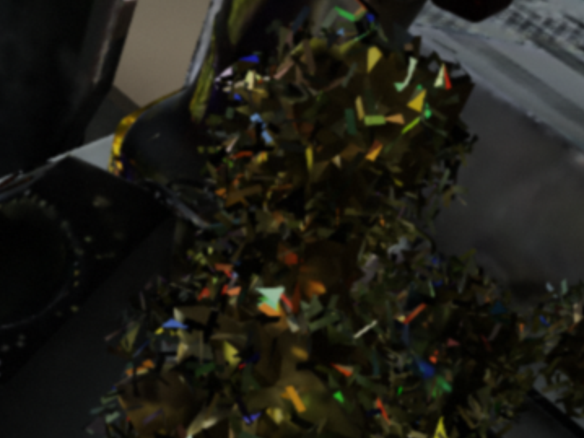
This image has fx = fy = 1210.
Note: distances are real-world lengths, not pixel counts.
**Question:** Calculate the distance from the spot at (342, 261) to the spot at (155, 108). Spell it out.
**Answer:** One hundred seventy-nine millimetres

**Question:** Looking at this photo, what's the depth of the spot at (342, 261)? Spell it out.
**Answer:** One hundred eighty-one millimetres

**Question:** Find the depth of the spot at (282, 336). Spell it out.
**Answer:** One hundred seventy-seven millimetres

**Question:** How much distance separates the camera from the spot at (80, 298)? Spell it out.
**Answer:** Two hundred forty-seven millimetres

**Question:** Find the depth of the spot at (205, 352). Spell it out.
**Answer:** One hundred seventy-four millimetres

